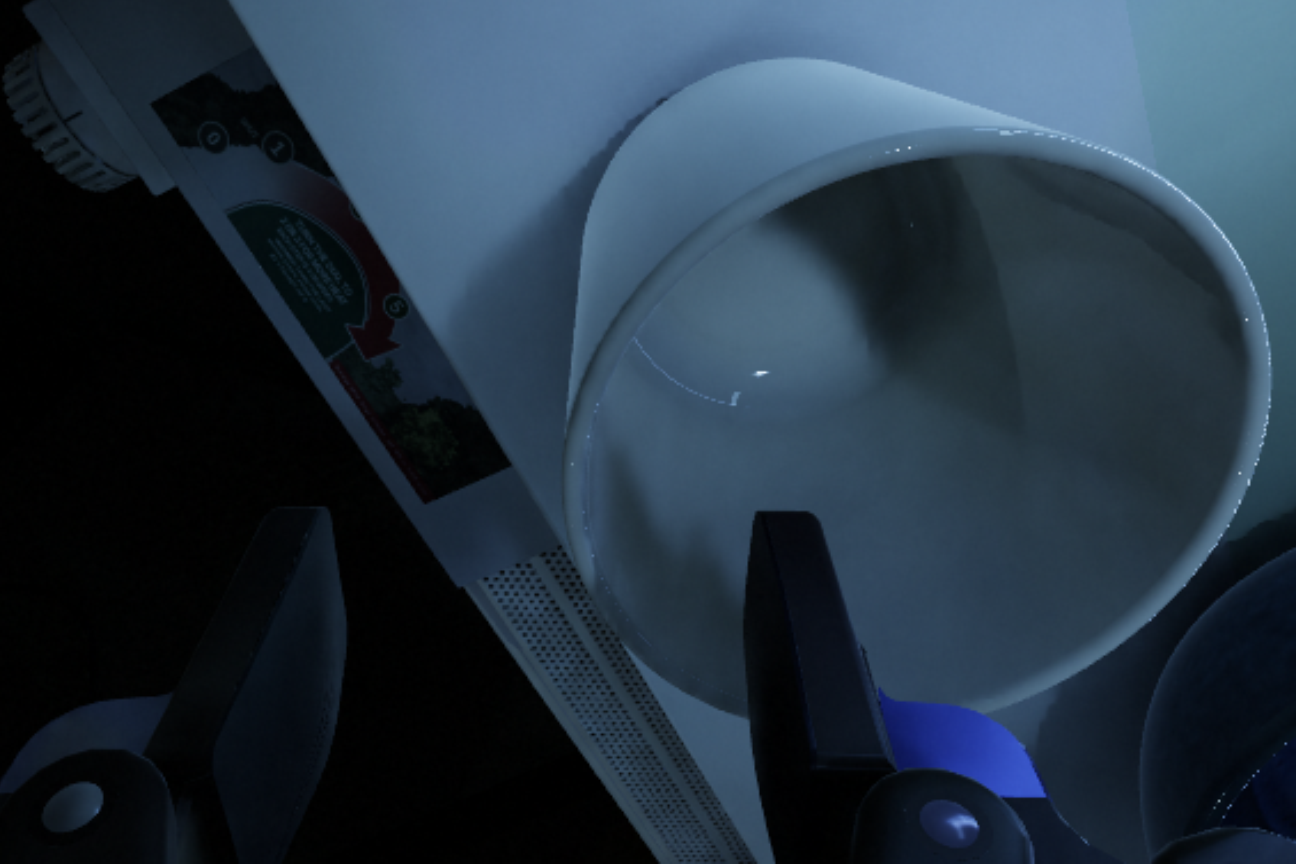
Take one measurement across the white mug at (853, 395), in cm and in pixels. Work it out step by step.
Physical size ≈ 9.0 cm
Edges: (571, 369), (1263, 434)
Apparent size = sqrt((1263 - 571)^2 + (434 - 369)^2) = 695 px
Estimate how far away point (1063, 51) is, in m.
0.196
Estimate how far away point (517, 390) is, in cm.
22.8
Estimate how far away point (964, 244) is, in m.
0.192
